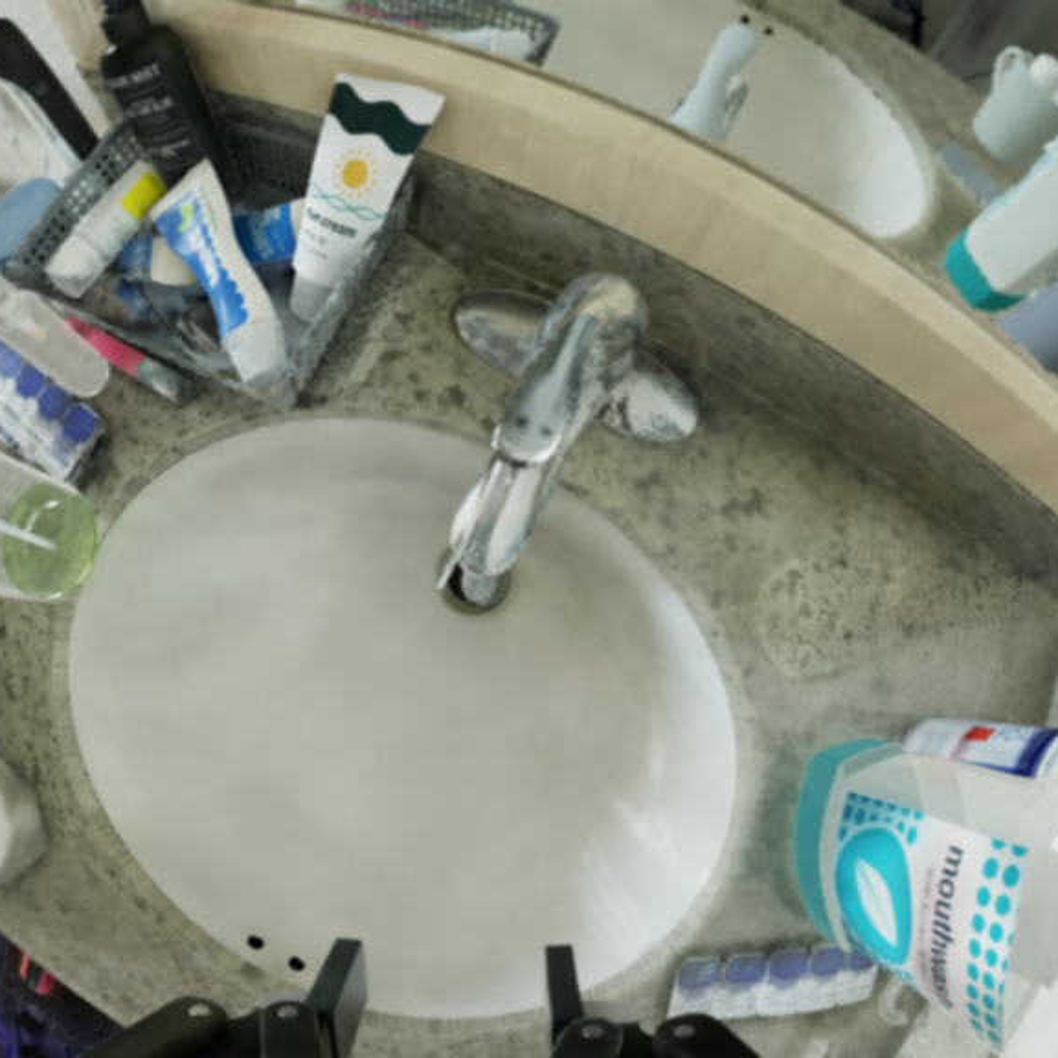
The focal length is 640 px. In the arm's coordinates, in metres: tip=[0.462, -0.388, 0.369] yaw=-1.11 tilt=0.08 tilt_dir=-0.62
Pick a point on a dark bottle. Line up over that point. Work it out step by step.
Dark bottle: pixel (144, 74)
Going straight down, the gripper lands at: (458, 767)
Offset right in the image ≈ -0.183 m
Offset up in the image ≈ 0.387 m
Image right, in the arm's axes = (cos(yaw), sin(yaw)) = (cos(-1.11), sin(-1.11)) = (0.445, -0.896)
Image up, in the arm's axes = (-sin(yaw), cos(yaw)) = (0.896, 0.445)
Move = offset right × image right + offset up × image up = -0.183 × (0.445, -0.896) + 0.387 × (0.896, 0.445) = (0.265, 0.336) m
Target = tip + move = (0.462, -0.388) + (0.265, 0.336) = (0.727, -0.052) m
Length of the move = √(0.265² + 0.336²) = 0.428 m
Already lined up (within 0.02 m)? 0.428 ≥ 0.02, so no
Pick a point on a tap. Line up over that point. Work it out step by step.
Tap: pixel (607, 311)
Going straight down, the gripper lands at: (458, 767)
Offset right in the image ≈ 0.060 m
Offset up in the image ≈ 0.224 m
Image right, in the arm's axes = (cos(yaw), sin(yaw)) = (cos(-1.11), sin(-1.11)) = (0.445, -0.896)
Image up, in the arm's axes = (-sin(yaw), cos(yaw)) = (0.896, 0.445)
Move = offset right × image right + offset up × image up = 0.060 × (0.445, -0.896) + 0.224 × (0.896, 0.445) = (0.227, 0.046) m
Target = tip + move = (0.462, -0.388) + (0.227, 0.046) = (0.689, -0.342) m
Length of the move = √(0.227² + 0.046²) = 0.232 m
Already lined up (within 0.02 m)? 0.232 ≥ 0.02, so no
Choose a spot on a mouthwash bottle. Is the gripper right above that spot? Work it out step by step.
Mouthwash bottle: pixel (884, 836)
Going straight down, the gripper lands at: (458, 767)
Offset right in the image ≈ 0.197 m
Offset up in the image ≈ -0.006 m
Image right, in the arm's axes = (cos(yaw), sin(yaw)) = (cos(-1.11), sin(-1.11)) = (0.445, -0.896)
Image up, in the arm's axes = (-sin(yaw), cos(yaw)) = (0.896, 0.445)
Move = offset right × image right + offset up × image up = 0.197 × (0.445, -0.896) + (-0.006) × (0.896, 0.445) = (0.082, -0.179) m
Target = tip + move = (0.462, -0.388) + (0.082, -0.179) = (0.544, -0.567) m
Length of the move = √(0.082² + (-0.179)²) = 0.197 m
Lined up (within 0.02 m)? 0.197 ≥ 0.02, so no
